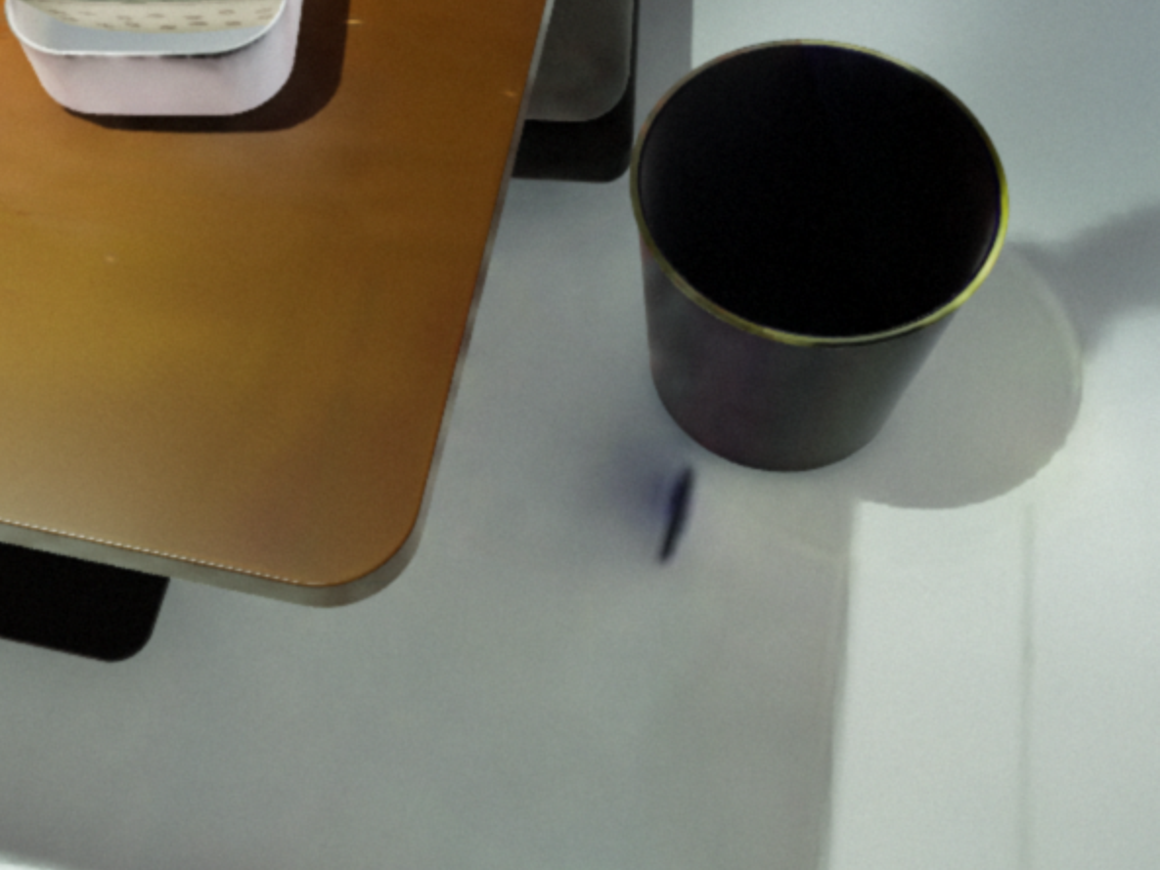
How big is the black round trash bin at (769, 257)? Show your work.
Real span ≈ 31.5 cm
Opposite edges: (668, 412), (907, 64)
Span in the image = √((907 − 668)² + (412 − 64)²) = 422 px
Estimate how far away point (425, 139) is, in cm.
73.2
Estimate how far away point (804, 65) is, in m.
1.19
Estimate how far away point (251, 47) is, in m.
0.70
